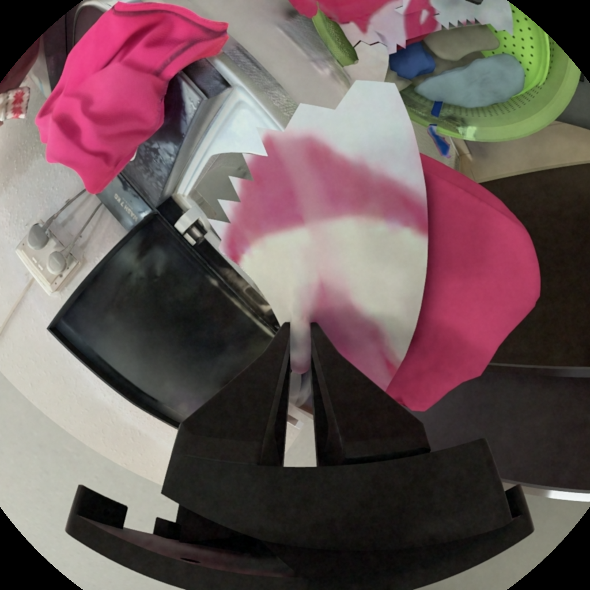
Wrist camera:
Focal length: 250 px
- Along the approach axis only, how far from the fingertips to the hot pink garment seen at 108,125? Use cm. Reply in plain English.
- Counting only the direction the gripper points, the hot pink garment seen at 108,125 is ahead of the jaw tips by 11 cm.
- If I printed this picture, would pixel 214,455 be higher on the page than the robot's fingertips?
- No.
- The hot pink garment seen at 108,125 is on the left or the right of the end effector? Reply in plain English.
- Relative to my fingers, the hot pink garment seen at 108,125 is on my left.
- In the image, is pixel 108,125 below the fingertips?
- No.
